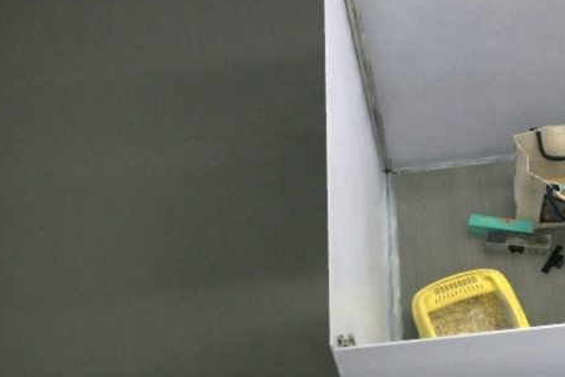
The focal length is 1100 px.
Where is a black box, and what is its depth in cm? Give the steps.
Position in the image: (538, 241)
Opposite edges: (486, 241), (551, 245)
Span in pixels = √((551 − 486)² + (245 − 241)²) = 65 px
Real span ≈ 18.7 cm
Distance = focal length × real span ÷ span in pixels = 1100 × 18.7 ÷ 65 = 316.5 cm
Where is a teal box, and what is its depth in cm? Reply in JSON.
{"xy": [501, 225], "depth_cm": 322.5}
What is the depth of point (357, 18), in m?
3.013
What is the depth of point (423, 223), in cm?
333.0
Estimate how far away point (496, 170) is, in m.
3.424
